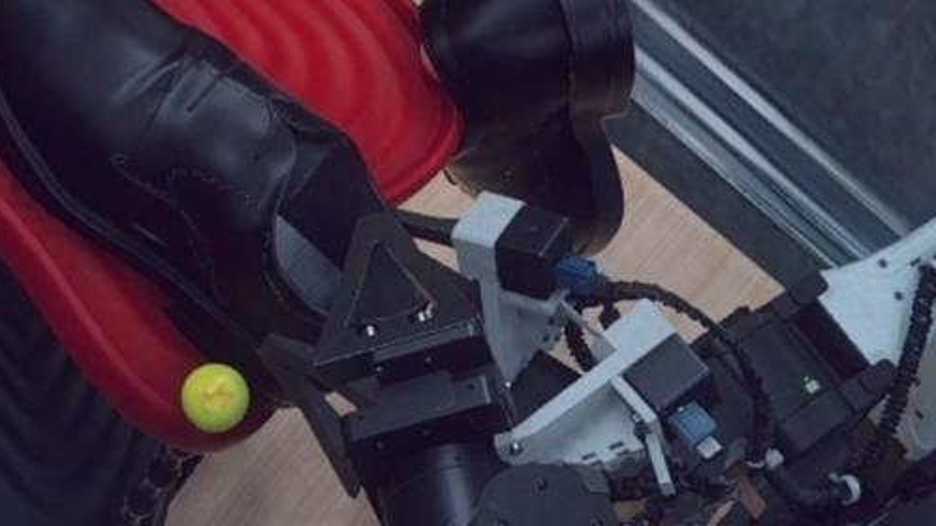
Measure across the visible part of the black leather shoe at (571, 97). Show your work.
Physical size ≈ 8.8 cm
Edges: (460, 116), (633, 88)
Size in pixels = √((633 - 460)² + (116 - 88)²) = 175 px
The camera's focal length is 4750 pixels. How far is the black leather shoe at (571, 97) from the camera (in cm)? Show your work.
Distance = focal length · physical size / size in pixels = 4750 · 8.8 / 175 = 238.9 cm
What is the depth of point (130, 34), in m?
2.162
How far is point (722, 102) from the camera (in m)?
3.664
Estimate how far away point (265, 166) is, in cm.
214.7
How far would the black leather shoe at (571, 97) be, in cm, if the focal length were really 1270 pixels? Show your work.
Distance = focal length · physical size / size in pixels = 1270 · 8.8 / 175 = 63.9 cm
